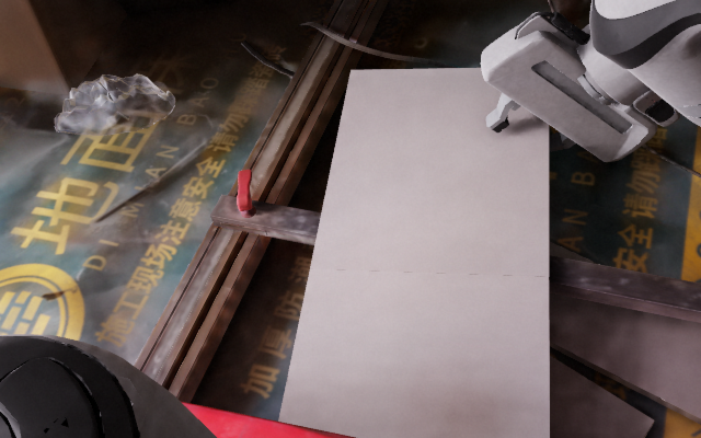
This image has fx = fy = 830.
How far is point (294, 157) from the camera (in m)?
0.934
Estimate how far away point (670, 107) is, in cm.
80.7
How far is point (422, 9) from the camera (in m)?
1.131
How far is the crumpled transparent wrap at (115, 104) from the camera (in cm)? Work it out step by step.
Physical size ≈ 14.5 cm
Edges: (62, 106), (175, 102)
Size in pixels = sqrt((175 - 62)^2 + (106 - 102)^2) = 113 px
Depth = focal length * physical size / size in pixels = 830 * 14.5 / 113 = 106.5 cm
